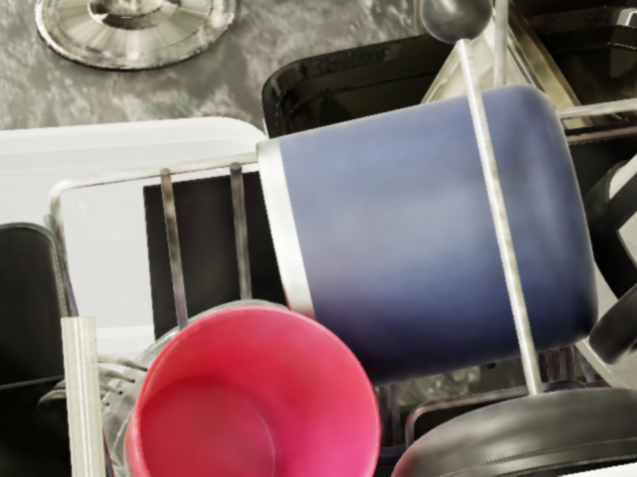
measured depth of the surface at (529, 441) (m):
0.749
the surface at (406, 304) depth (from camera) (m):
0.839
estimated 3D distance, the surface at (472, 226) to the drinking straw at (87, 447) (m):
0.148
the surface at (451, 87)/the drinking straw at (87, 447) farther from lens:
surface at (451, 87)
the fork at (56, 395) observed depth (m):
0.806
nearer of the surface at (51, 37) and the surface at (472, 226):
surface at (472, 226)
